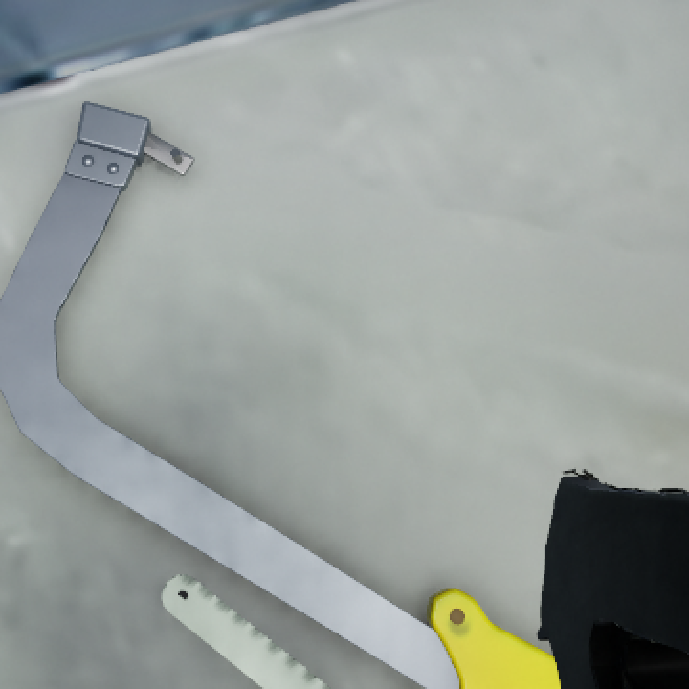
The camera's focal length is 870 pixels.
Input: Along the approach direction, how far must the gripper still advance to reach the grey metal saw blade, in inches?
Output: 5.5
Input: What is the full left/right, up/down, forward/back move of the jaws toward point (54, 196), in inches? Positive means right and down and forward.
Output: [-2.2, -0.3, +7.8]
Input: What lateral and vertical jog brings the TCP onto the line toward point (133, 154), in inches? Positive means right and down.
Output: [-1.3, -0.8]
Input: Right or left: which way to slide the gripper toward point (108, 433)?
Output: left
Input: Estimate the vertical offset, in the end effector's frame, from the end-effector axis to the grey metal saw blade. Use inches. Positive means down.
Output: +4.5
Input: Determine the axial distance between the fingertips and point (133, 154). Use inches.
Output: 8.0
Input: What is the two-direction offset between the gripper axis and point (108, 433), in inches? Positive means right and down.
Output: [-1.5, +2.2]
